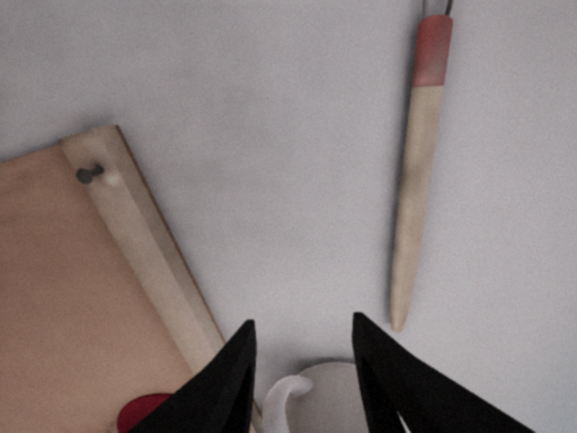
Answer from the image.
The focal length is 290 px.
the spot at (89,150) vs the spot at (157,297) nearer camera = The spot at (89,150)
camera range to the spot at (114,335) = 20.3 centimetres
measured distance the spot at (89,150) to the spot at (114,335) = 13.4 centimetres
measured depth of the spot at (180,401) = 6.1 centimetres
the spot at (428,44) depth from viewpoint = 12.7 centimetres
